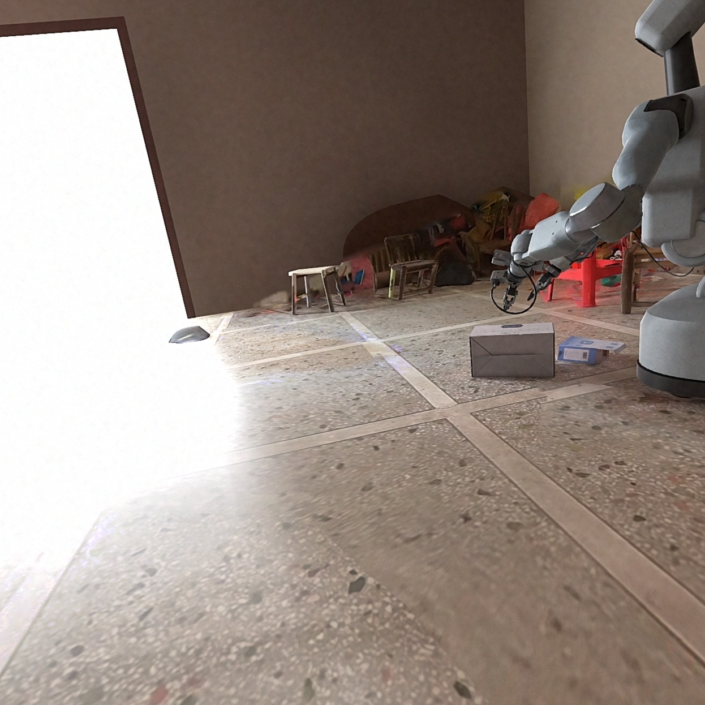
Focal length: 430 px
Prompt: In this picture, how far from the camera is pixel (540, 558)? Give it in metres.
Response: 0.72 metres or so.

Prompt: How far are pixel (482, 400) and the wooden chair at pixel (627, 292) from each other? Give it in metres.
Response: approx 1.28 metres

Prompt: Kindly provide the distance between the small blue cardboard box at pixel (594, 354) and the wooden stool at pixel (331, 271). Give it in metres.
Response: I get 2.28 metres.

